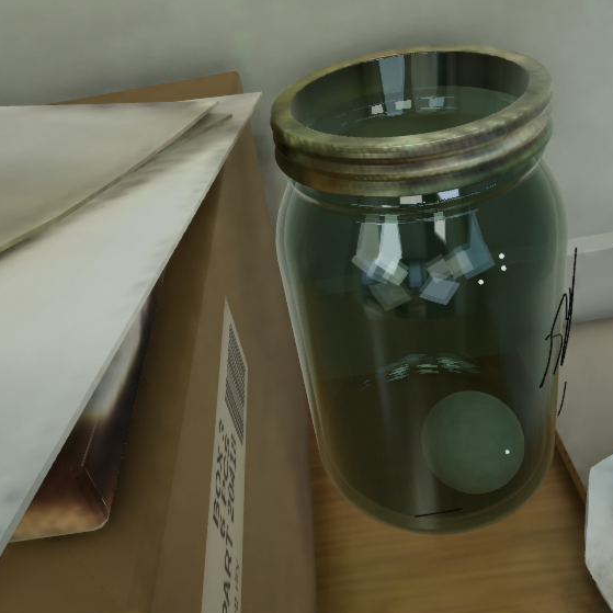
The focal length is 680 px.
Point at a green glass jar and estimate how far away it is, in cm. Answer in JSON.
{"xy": [373, 291], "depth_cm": 19.9}
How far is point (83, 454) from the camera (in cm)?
8.5
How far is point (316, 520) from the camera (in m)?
0.28
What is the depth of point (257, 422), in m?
0.17
